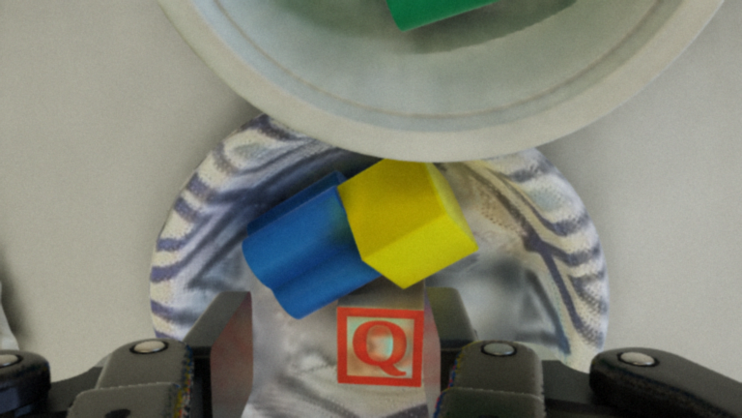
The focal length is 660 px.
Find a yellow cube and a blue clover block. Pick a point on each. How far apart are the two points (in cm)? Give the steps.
Yellow cube: pixel (402, 213), depth ≈ 20.1 cm
Blue clover block: pixel (305, 239), depth ≈ 21.3 cm
Offset in the image plane ≈ 3.2 cm
Depth offset = 21.3 - 20.1 = 1.2 cm
Distance = √(offset in the image plane² + depth offset²) = √(3.2² + 1.2²) = 3.4 cm
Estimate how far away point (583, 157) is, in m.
0.232
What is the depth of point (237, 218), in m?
0.230
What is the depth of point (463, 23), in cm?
21.2
